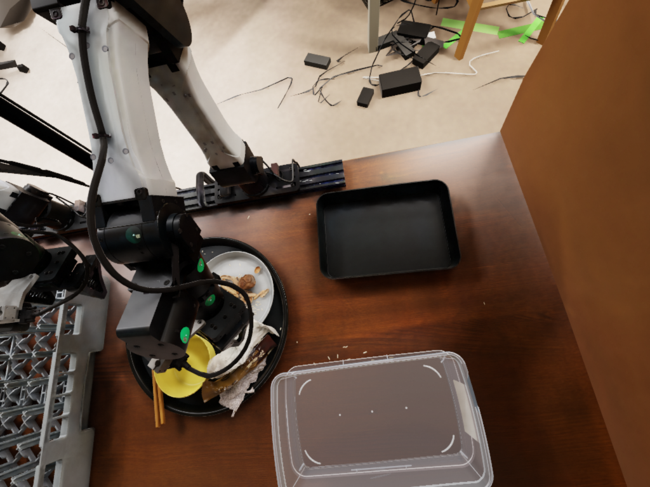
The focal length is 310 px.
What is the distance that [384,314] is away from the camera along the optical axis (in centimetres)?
60.9

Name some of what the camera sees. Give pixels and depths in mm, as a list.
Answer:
- crumpled tissue (228, 397): 589 mm
- grey dishwasher rack (69, 442): 587 mm
- oval plate (265, 281): 658 mm
- black rectangular tray (392, 215): 657 mm

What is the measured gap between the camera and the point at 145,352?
0.326 metres

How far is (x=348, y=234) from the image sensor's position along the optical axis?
0.661 metres

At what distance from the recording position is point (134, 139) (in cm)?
29.4

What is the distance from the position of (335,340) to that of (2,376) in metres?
0.755

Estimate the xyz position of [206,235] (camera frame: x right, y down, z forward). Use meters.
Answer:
(-0.278, -0.019, 0.719)

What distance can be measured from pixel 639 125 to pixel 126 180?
1.796 feet

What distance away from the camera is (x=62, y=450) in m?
0.573

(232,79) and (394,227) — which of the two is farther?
(232,79)

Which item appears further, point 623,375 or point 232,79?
point 232,79

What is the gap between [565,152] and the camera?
1.517ft

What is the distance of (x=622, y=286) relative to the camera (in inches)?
15.96

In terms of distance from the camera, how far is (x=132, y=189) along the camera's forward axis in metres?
0.293

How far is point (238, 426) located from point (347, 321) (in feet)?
0.959

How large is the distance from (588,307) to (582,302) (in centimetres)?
1.4

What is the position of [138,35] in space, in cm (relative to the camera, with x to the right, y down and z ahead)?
(-18.6, -20.7, 30.5)
